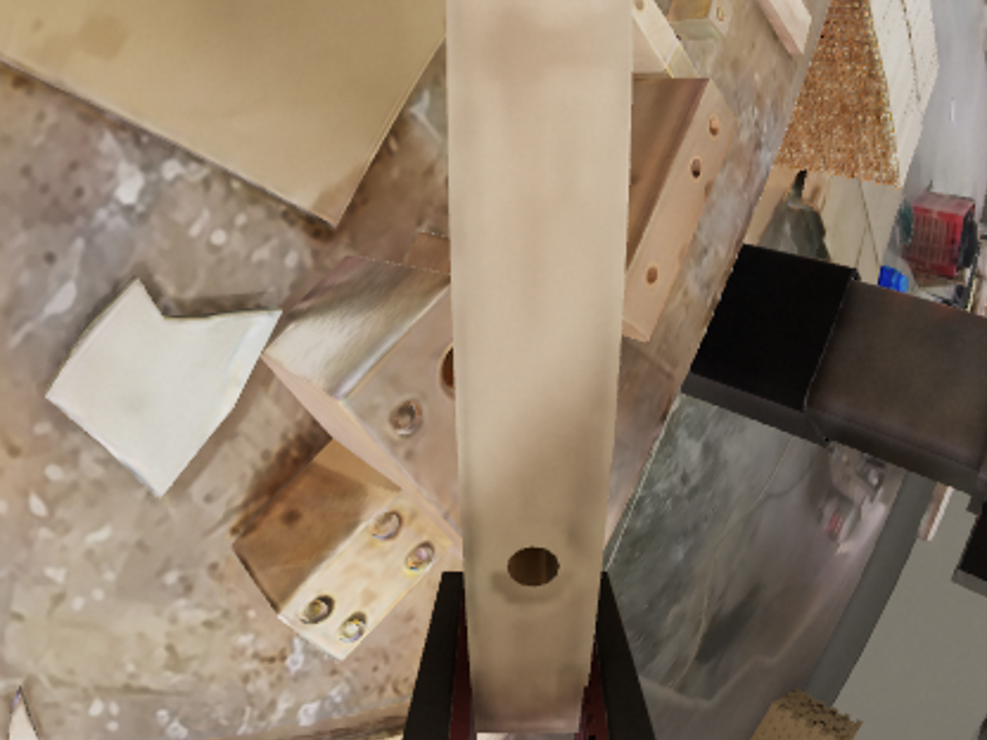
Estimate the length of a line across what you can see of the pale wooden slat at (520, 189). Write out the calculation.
Real size ≈ 2.0 cm
Endpoints: (449, 189), (628, 189)
Size in pixels = 628 - 449 = 179 px
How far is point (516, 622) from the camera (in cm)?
9.2
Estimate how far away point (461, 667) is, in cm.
10.3
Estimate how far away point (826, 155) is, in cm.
144.2
